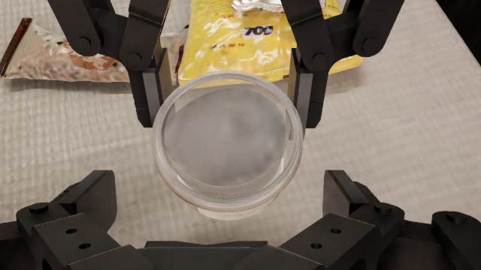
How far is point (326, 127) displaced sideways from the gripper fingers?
Estimate: 9.4 centimetres to the right.
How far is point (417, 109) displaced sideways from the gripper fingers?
Estimate: 18.7 centimetres to the right.
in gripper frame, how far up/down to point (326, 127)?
Go 2.2 centimetres down.
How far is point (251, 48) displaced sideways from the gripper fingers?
Estimate: 1.9 centimetres to the right.
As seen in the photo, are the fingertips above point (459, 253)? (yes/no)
Yes.
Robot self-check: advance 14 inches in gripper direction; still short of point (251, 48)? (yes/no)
no
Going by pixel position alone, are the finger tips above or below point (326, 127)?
The finger tips appear below point (326, 127) in the picture.
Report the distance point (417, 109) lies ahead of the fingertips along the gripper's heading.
About 23.5 centimetres, forward only.
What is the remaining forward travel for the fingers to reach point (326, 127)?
22.3 centimetres in the pointing direction.
